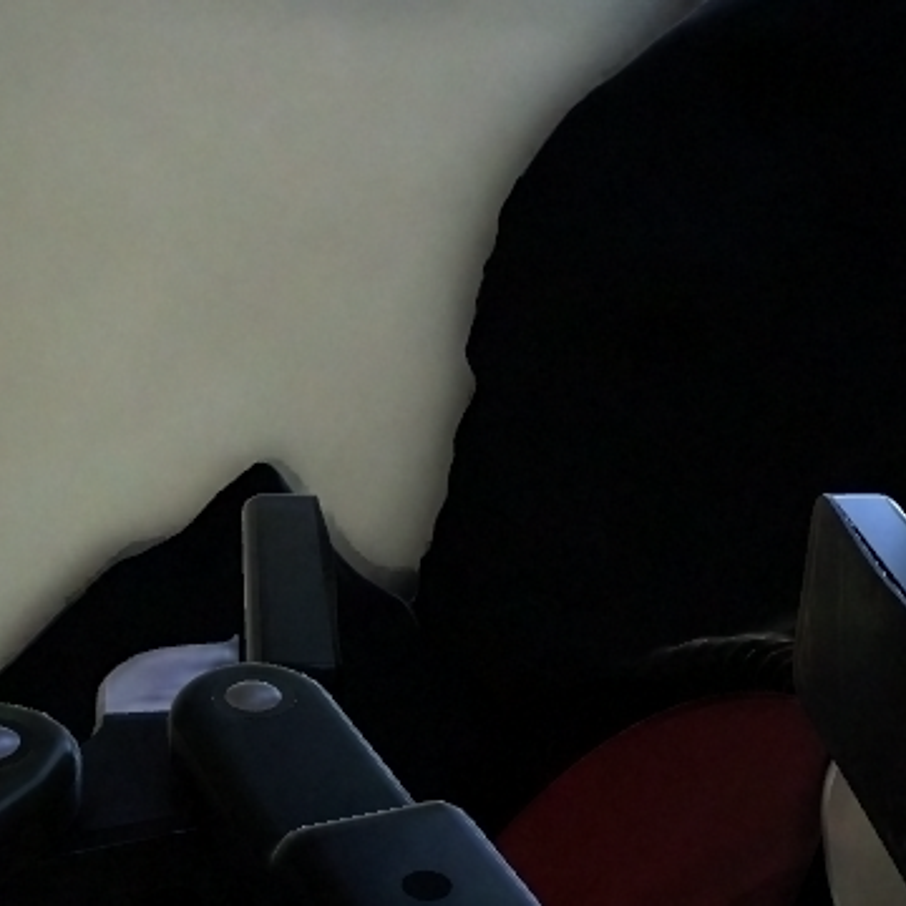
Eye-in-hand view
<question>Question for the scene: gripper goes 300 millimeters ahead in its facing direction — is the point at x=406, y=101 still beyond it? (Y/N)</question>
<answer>N.</answer>
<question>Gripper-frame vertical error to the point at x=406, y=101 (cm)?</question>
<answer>Move 1.1 centimeters up.</answer>
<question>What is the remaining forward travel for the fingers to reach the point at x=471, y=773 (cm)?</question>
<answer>16.6 centimeters ahead.</answer>
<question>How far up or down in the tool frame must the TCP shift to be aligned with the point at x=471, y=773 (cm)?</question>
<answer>Shift 12.9 centimeters down.</answer>
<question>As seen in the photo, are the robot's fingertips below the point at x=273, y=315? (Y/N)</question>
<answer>Y.</answer>
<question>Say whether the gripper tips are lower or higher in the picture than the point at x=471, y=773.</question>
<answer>The gripper tips are higher in the picture.</answer>
